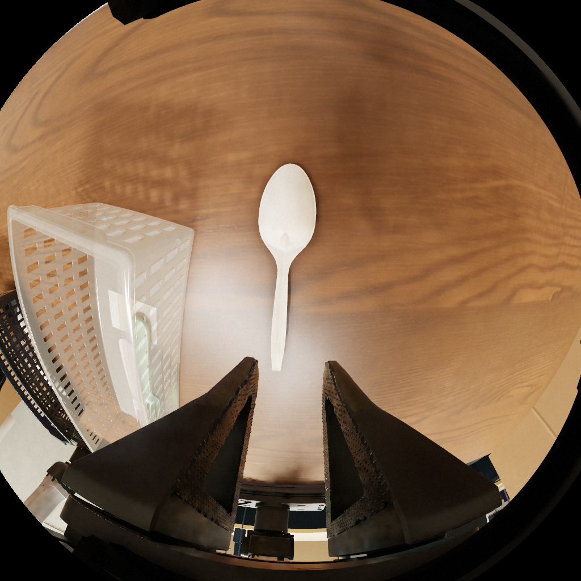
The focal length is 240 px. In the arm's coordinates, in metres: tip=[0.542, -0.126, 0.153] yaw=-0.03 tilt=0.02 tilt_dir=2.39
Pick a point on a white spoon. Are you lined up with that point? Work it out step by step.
White spoon: pixel (291, 214)
Where the gripper would land: (295, 287)
Gap right in the image ≈ -0.005 m
Gap up in the image ≈ 0.054 m
Image right, in the arm's axes = (cos(yaw), sin(yaw)) = (cos(-0.03), sin(-0.03)) = (1.000, -0.030)
Image up, in the arm's axes = (-sin(yaw), cos(yaw)) = (0.030, 1.000)
Move = gap right · image right + gap up · image up = -0.005 · (1.000, -0.030) + 0.054 · (0.030, 1.000) = (-0.003, 0.054) m
Goal = tip + move = (0.542, -0.126) + (-0.003, 0.054) = (0.539, -0.072) m
Distance to move = √((-0.003)² + 0.054²) = 0.054 m
Lined up (within 0.02 m)? 0.054 ≥ 0.02, so no
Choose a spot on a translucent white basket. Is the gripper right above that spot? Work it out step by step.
Translucent white basket: pixel (155, 268)
Where the gripper would land: (295, 287)
Gap right in the image ≈ -0.113 m
Gap up in the image ≈ 0.013 m
Image right, in the arm's axes = (cos(yaw), sin(yaw)) = (cos(-0.03), sin(-0.03)) = (1.000, -0.030)
Image up, in the arm's axes = (-sin(yaw), cos(yaw)) = (0.030, 1.000)
Move = gap right · image right + gap up · image up = -0.113 · (1.000, -0.030) + 0.013 · (0.030, 1.000) = (-0.113, 0.016) m
Goal = tip + move = (0.542, -0.126) + (-0.113, 0.016) = (0.429, -0.110) m
Distance to move = √((-0.113)² + 0.016²) = 0.114 m
Lined up (within 0.02 m)? 0.114 ≥ 0.02, so no
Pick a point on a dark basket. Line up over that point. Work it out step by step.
Dark basket: pixel (53, 413)
Where the gripper would land: (295, 287)
Gap right in the image ≈ -0.391 m
Gap up in the image ≈ -0.220 m
Image right, in the arm's axes = (cos(yaw), sin(yaw)) = (cos(-0.03), sin(-0.03)) = (1.000, -0.030)
Image up, in the arm's axes = (-sin(yaw), cos(yaw)) = (0.030, 1.000)
Move = gap right · image right + gap up · image up = -0.391 · (1.000, -0.030) + (-0.220) · (0.030, 1.000) = (-0.398, -0.208) m
Goal = tip + move = (0.542, -0.126) + (-0.398, -0.208) = (0.144, -0.334) m
Distance to move = √((-0.398)² + (-0.208)²) = 0.449 m
Lined up before moving (within 0.02 m)? 0.449 ≥ 0.02, so no
